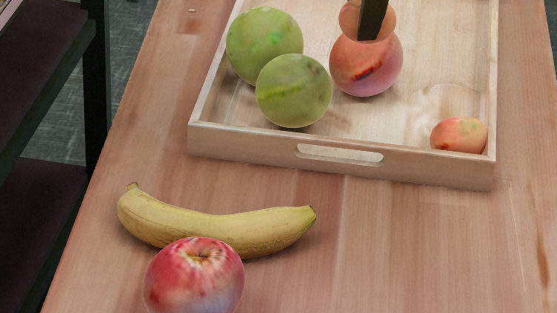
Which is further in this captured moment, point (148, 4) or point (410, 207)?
point (148, 4)

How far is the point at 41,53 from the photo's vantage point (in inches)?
62.72

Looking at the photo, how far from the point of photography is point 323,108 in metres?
1.302

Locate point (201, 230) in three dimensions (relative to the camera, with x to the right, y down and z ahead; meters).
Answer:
(-0.064, 0.062, 1.130)

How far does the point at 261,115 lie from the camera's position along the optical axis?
1.344m

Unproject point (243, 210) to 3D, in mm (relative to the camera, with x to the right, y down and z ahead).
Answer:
(-31, 49, 1213)

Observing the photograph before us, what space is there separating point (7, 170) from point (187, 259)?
46.1 centimetres

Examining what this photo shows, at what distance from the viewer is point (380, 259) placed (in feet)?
3.815

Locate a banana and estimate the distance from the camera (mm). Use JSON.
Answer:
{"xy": [149, 218], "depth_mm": 1140}

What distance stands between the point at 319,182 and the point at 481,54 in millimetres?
317

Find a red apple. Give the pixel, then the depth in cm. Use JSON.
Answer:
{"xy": [198, 295], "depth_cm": 102.2}

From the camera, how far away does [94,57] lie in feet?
5.671

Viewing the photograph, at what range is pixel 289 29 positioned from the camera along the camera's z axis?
1.357 meters

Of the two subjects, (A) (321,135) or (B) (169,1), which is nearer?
(A) (321,135)

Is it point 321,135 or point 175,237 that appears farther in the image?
point 321,135

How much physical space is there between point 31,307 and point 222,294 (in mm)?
647

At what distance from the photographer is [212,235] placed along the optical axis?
3.710ft

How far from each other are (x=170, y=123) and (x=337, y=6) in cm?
31.8

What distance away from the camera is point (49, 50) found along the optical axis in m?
1.599
